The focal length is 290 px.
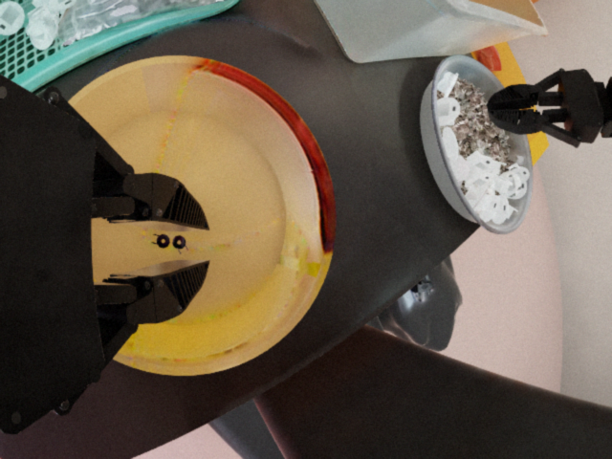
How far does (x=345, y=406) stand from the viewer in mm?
223

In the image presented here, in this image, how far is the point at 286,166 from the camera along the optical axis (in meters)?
0.22

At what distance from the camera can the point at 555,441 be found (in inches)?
3.66

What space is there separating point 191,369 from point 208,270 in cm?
7.7

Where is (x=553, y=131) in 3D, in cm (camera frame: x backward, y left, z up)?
(-25.3, -30.0, 11.9)

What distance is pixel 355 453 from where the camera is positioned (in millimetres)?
169

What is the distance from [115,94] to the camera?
15.2cm

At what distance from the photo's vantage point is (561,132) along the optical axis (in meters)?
0.24

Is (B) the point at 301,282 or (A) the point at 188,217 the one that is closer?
(A) the point at 188,217

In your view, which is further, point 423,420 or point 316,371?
point 316,371

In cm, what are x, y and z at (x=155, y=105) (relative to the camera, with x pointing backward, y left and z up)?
(-18.7, 11.3, 9.3)

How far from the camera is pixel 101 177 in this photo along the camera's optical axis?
100 mm

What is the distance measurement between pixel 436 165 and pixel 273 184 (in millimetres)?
174

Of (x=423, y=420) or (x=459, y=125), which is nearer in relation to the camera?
(x=423, y=420)

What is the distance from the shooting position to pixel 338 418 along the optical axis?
21.3 centimetres

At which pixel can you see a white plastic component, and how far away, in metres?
(476, 194), 0.283 metres

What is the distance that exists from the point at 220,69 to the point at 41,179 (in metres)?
0.15

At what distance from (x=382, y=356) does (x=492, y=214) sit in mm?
197
